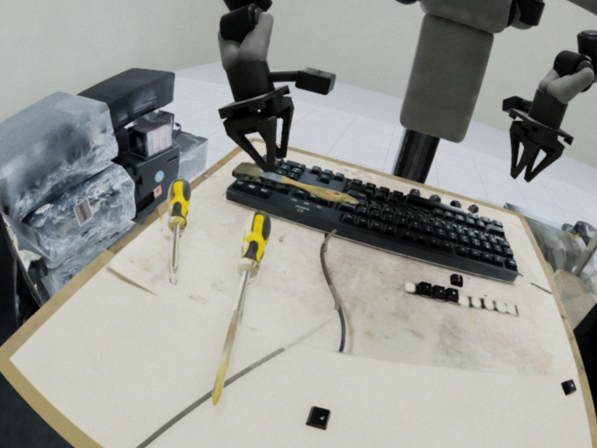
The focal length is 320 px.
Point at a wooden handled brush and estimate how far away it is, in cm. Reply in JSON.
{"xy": [243, 169], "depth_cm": 46.1}
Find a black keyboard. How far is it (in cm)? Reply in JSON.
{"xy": [376, 209], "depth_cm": 44.3}
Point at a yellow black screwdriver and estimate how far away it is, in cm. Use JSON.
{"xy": [256, 241], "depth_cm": 33.9}
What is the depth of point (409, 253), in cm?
39.2
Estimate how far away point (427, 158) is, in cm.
84.4
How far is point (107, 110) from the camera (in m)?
0.819
